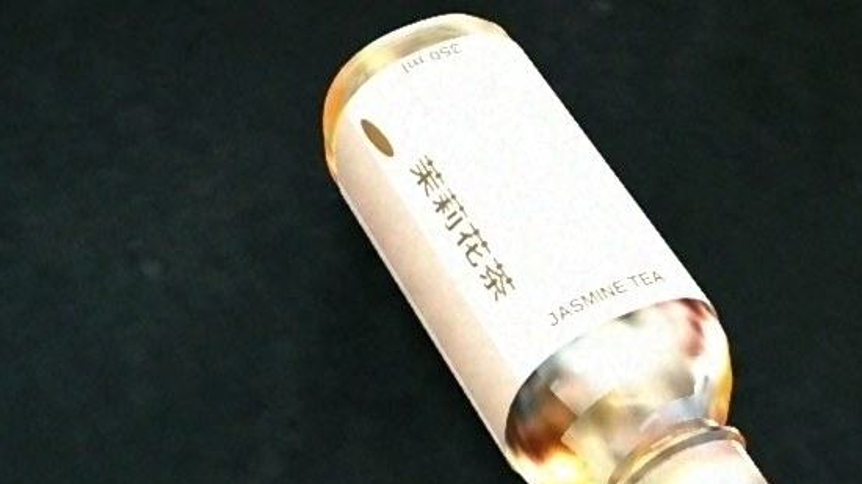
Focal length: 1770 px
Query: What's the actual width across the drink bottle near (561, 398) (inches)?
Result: 2.7 inches
